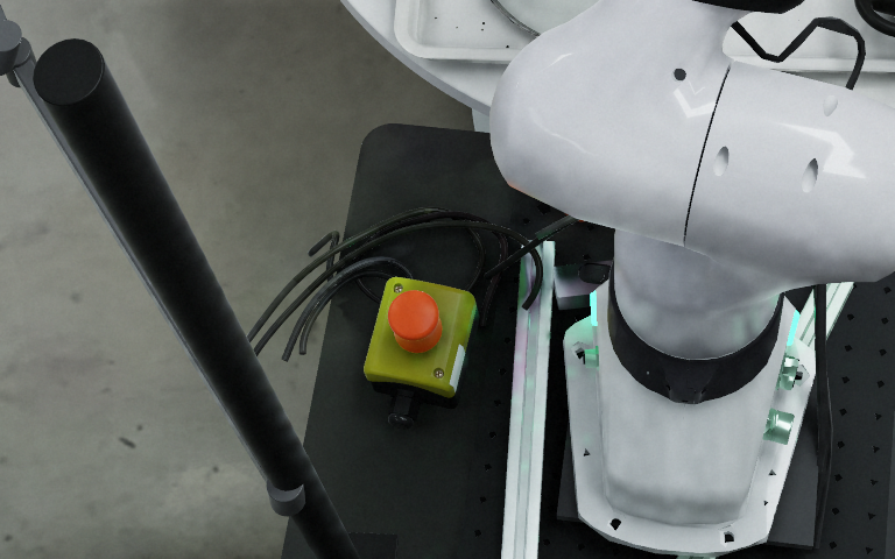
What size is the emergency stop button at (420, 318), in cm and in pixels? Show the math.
Actual size: about 3.7 cm
Edges: (393, 331), (438, 311)
Size in the image = sqrt((438 - 393)^2 + (331 - 311)^2) = 49 px
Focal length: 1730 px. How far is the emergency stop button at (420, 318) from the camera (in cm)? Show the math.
Depth = focal length * actual size / size in the image = 1730 * 3.7 / 49 = 130.6 cm
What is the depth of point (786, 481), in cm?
124.9
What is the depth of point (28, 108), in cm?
248.4
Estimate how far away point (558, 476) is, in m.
1.299
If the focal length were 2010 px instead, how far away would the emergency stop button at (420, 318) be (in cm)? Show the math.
Depth = focal length * actual size / size in the image = 2010 * 3.7 / 49 = 151.8 cm
